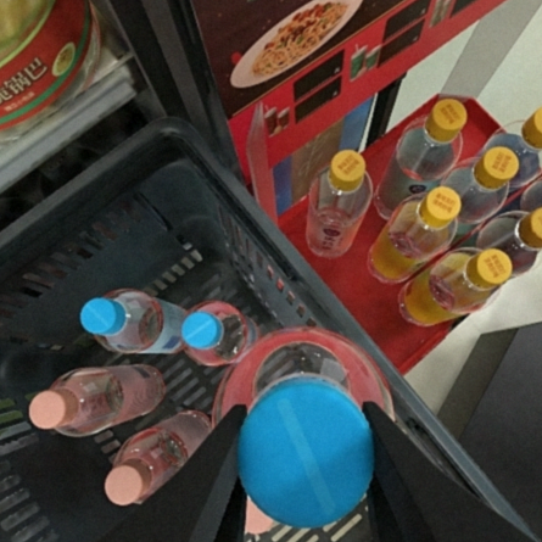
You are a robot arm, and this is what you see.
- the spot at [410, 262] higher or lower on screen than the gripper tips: higher
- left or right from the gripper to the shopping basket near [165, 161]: left
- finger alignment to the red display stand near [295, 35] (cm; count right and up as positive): (-0.2, 9.4)
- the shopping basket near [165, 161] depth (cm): 37.2
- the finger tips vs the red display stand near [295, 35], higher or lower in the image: lower
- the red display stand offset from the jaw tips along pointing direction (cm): 20.8
